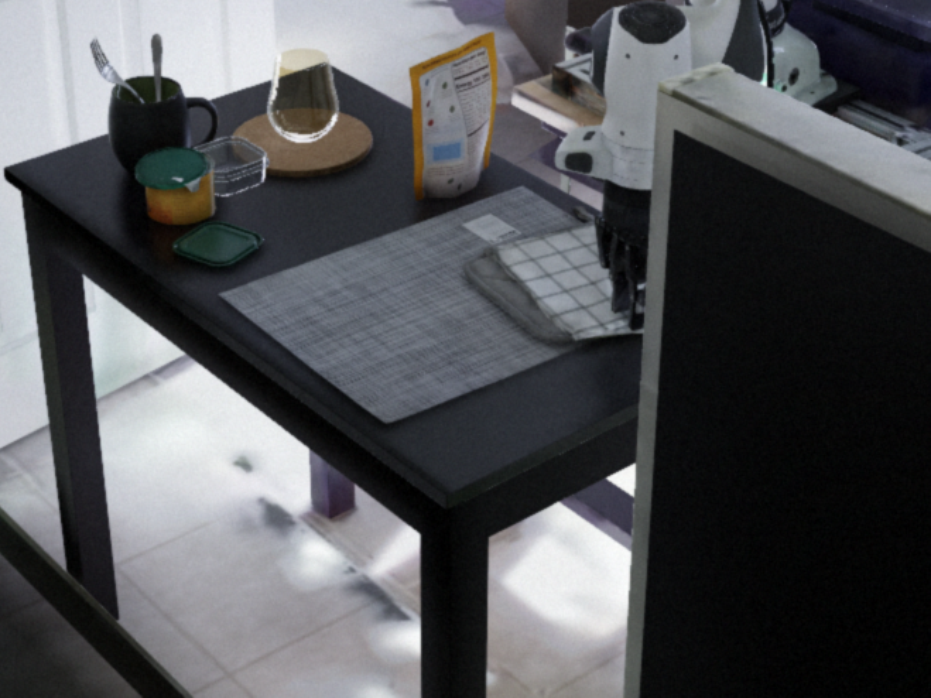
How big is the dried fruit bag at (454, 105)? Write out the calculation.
True span ≈ 18.9 cm
Edge pixels: (452, 49), (458, 196)
Apparent span = √((458 − 452)² + (196 − 49)²) = 147 px
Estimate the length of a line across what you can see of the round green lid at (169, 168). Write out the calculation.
True span ≈ 8.9 cm
Edge pixels: (135, 168), (207, 168)
Apparent span = 207 − 135 = 72 px
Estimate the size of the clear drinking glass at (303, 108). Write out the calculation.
True span ≈ 12.3 cm
Edge pixels: (303, 48), (303, 142)
Apparent span = 142 − 48 = 94 px
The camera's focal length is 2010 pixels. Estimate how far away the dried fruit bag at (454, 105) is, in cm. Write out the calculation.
Distance from the camera = focal length × true span ÷ apparent span = 2010 × 18.9 ÷ 147 = 258.4 cm
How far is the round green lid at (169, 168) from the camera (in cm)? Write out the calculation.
Distance from the camera = focal length × true span ÷ apparent span = 2010 × 8.9 ÷ 72 = 248.5 cm
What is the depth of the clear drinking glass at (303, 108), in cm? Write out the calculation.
Distance from the camera = focal length × true span ÷ apparent span = 2010 × 12.3 ÷ 94 = 263.0 cm
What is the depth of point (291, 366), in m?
2.158
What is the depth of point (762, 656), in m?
1.852
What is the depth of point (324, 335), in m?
2.208
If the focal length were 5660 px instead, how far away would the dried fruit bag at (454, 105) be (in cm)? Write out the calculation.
Distance from the camera = focal length × true span ÷ apparent span = 5660 × 18.9 ÷ 147 = 727.7 cm
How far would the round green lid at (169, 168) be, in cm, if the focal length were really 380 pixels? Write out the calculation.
Distance from the camera = focal length × true span ÷ apparent span = 380 × 8.9 ÷ 72 = 47.0 cm
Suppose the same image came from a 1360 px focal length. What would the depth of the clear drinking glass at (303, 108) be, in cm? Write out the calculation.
Distance from the camera = focal length × true span ÷ apparent span = 1360 × 12.3 ÷ 94 = 178.0 cm
